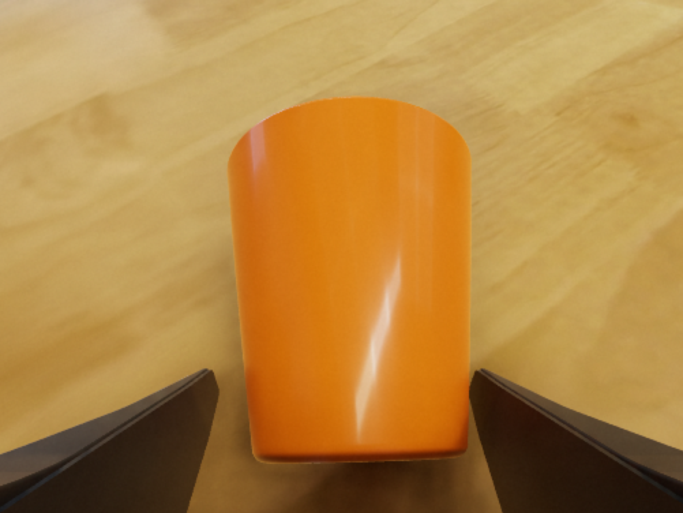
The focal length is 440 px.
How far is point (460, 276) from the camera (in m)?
0.111
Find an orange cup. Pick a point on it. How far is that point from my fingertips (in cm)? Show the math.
Where the fingertips would meet: at (343, 379), depth ~ 12.8 cm
Orange cup: at (364, 173), depth ~ 10.4 cm
Forward = object depth - fingertip depth = 10.4 - 12.8 = -2.4 cm
Right of the fingertips ~ 0.5 cm
Down from the fingertips ~ -5.4 cm
Straight-line distance = sqrt(forward**2 + right**2 + down**2) = sqrt((-2.4)**2 + 0.5**2 + (-5.4)**2) = 5.9 cm
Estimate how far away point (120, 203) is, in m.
0.200
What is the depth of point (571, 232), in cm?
17.4
